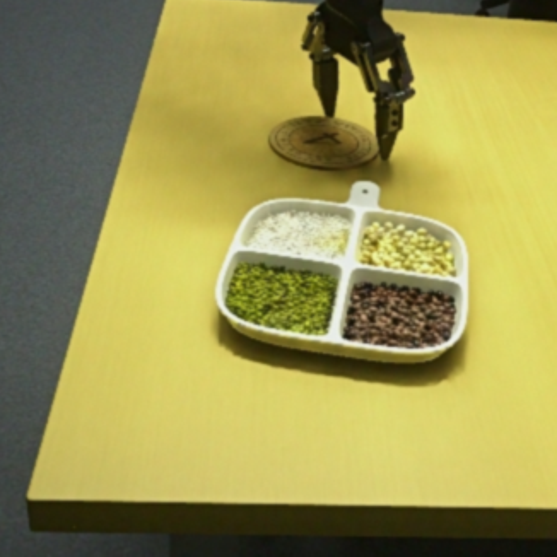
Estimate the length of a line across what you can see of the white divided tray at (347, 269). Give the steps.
Actual size ≈ 16.7 cm
Edges: (229, 249), (467, 285)
Apparent size = √((467 − 229)² + (285 − 249)²) = 241 px
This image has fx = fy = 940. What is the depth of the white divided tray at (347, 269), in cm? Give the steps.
Depth = focal length × actual size / apparent size = 940 × 16.7 / 241 = 65.1 cm
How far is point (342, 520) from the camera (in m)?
0.502
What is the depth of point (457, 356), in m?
0.611
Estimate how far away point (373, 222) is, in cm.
72.2
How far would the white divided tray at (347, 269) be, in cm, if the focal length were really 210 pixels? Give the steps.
Depth = focal length × actual size / apparent size = 210 × 16.7 / 241 = 14.6 cm
